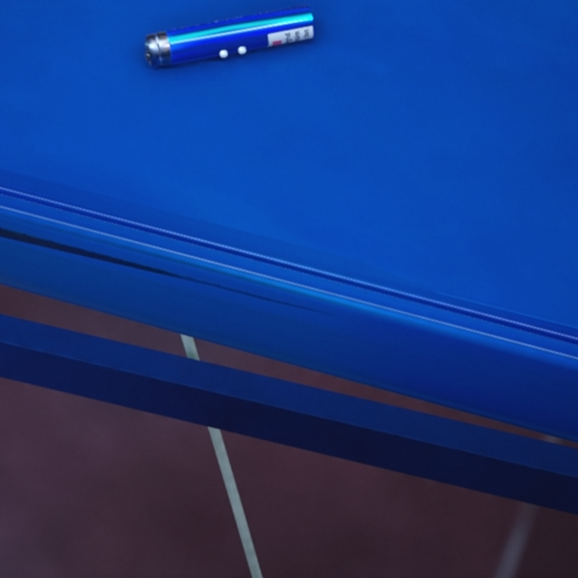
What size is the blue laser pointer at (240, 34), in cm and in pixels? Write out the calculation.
Physical span ≈ 6.4 cm
Edge pixels: (144, 53), (313, 21)
Span in pixels = sqrt((313 - 144)^2 + (53 - 21)^2) = 172 px
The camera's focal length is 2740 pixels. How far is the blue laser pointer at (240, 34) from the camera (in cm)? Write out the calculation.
Distance = focal length * physical span / span in pixels = 2740 * 6.4 / 172 = 102.0 cm
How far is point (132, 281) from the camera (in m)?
0.97
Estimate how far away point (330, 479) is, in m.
1.97
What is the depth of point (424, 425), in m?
1.67
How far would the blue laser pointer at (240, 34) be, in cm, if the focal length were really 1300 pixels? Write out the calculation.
Distance = focal length * physical span / span in pixels = 1300 * 6.4 / 172 = 48.4 cm
